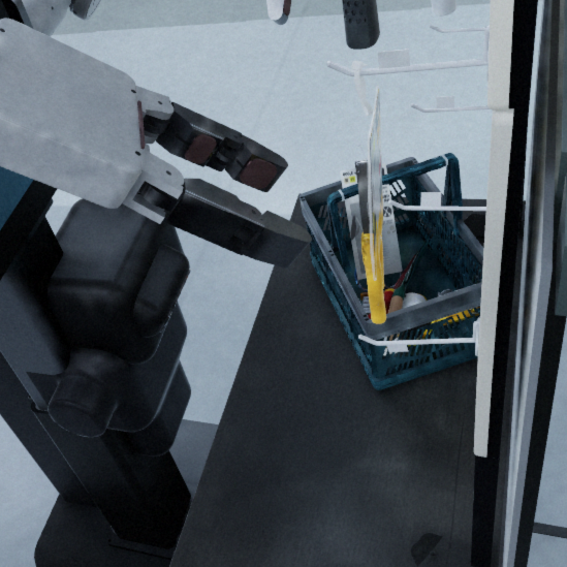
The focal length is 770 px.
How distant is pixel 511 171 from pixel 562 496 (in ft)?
5.194

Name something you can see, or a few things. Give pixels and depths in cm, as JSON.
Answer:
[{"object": "yellow pliers", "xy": [375, 203], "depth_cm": 58.2}]

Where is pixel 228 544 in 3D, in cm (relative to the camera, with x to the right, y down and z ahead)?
(-7.4, 34.7, 101.7)

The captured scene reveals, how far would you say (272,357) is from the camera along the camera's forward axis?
1.220 metres

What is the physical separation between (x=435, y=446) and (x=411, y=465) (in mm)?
43

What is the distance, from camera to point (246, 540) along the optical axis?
1018 millimetres

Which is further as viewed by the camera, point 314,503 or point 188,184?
point 314,503

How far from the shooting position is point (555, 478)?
193.6cm

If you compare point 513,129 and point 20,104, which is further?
point 20,104

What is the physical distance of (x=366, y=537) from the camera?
1000 millimetres

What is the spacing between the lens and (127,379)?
1.212 m

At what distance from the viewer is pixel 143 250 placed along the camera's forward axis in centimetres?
115.4

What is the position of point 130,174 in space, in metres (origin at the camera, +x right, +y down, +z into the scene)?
(-0.115, -0.082, 0.563)

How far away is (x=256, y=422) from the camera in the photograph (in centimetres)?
114.1

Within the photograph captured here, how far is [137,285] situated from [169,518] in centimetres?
70.2

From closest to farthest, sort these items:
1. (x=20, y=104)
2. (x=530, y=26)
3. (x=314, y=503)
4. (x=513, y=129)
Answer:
1. (x=530, y=26)
2. (x=513, y=129)
3. (x=20, y=104)
4. (x=314, y=503)

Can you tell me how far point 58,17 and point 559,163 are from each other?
855 mm

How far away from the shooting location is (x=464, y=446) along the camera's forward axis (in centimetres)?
107.0
